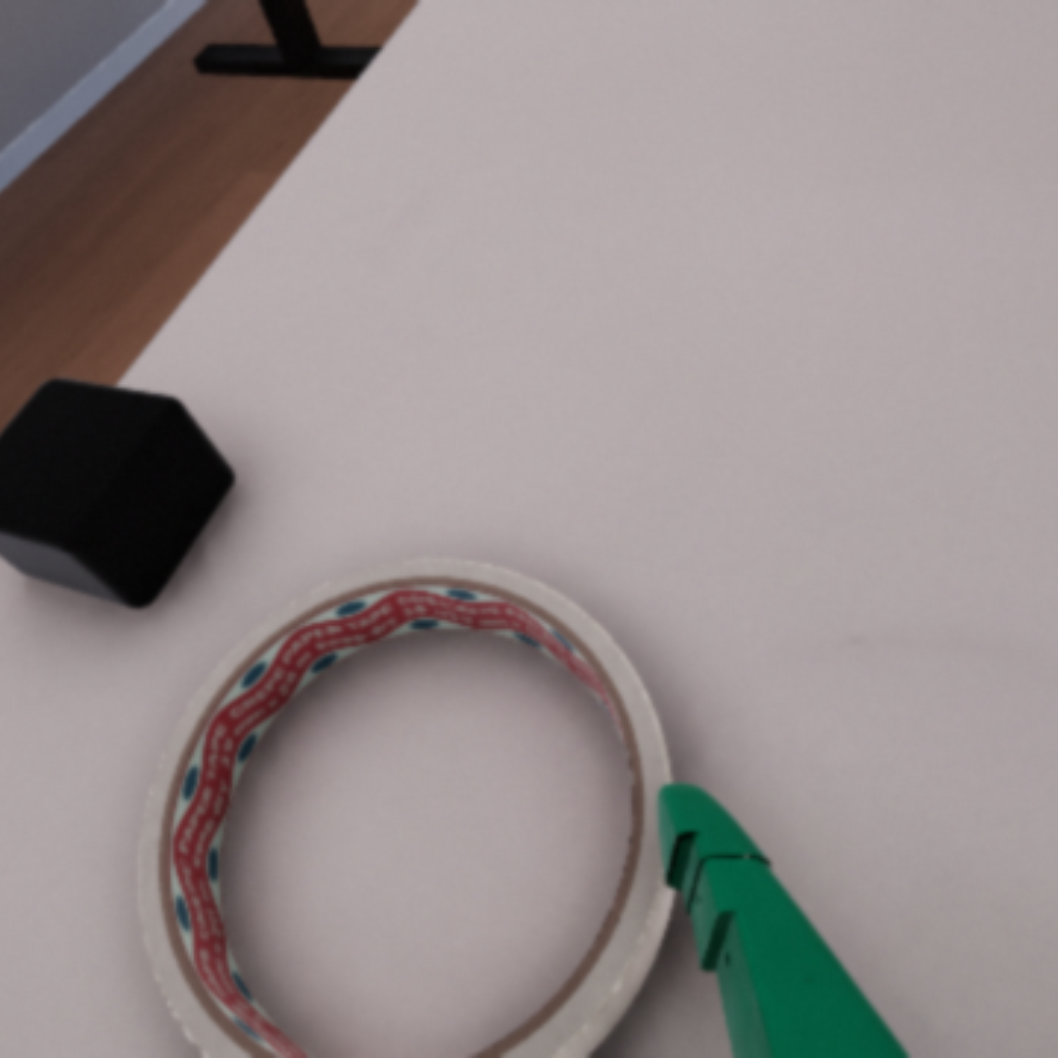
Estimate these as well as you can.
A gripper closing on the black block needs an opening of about 5.3 cm.
